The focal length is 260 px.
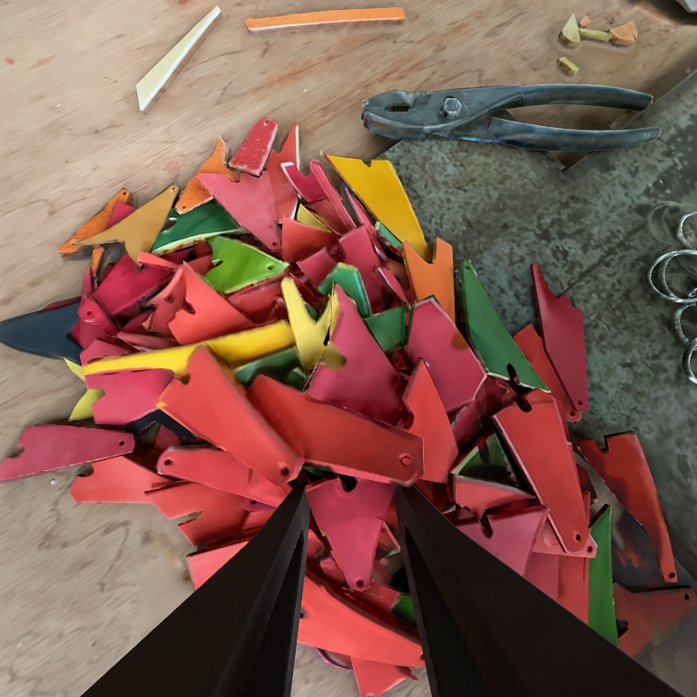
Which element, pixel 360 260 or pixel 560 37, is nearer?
pixel 360 260

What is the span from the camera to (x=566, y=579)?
0.387ft

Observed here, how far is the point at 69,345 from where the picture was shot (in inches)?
5.55

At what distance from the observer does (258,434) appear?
8.7cm

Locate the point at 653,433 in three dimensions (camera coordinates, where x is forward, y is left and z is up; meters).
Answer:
(0.125, -0.145, -0.040)

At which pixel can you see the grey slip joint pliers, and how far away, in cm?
(397,113), 14.3 cm

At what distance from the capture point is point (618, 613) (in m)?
0.123

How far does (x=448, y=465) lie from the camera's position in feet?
0.343

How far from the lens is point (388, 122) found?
14.2 centimetres

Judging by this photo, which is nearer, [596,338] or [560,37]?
[596,338]

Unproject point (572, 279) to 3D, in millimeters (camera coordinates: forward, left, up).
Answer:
(138, -117, 36)

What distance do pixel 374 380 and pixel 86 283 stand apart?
16.2 centimetres

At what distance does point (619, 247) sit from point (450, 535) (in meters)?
0.174

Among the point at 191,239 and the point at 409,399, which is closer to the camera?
the point at 409,399

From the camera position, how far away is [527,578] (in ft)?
0.379

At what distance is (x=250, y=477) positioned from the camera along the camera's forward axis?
0.106 metres

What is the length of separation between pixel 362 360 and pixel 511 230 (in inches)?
4.66

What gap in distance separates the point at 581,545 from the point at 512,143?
0.636 ft
